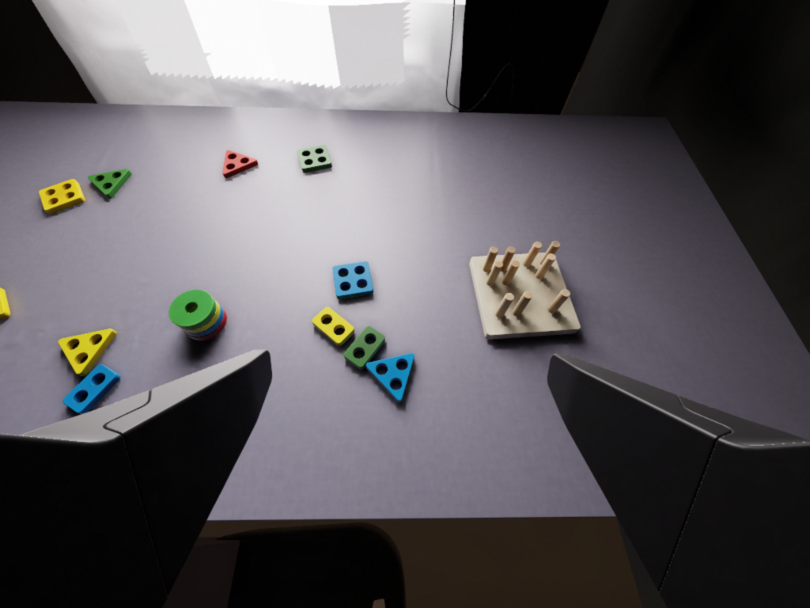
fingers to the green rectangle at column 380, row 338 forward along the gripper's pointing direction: 0.252 m
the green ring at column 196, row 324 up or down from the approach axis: down
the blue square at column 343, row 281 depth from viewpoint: 0.414 m
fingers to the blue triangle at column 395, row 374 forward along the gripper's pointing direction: 0.223 m
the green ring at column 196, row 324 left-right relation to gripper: left
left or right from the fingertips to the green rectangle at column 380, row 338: left
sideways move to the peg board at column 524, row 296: 0.130 m right
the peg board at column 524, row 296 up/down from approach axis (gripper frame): 0.054 m down
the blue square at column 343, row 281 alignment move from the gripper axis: 0.068 m left and 0.052 m down
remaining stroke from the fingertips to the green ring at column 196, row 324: 0.240 m
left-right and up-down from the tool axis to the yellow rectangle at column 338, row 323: 0.069 m left and 0.090 m down
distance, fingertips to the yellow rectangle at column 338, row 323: 0.289 m
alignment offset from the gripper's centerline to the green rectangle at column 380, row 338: 0.023 m left and 0.103 m down
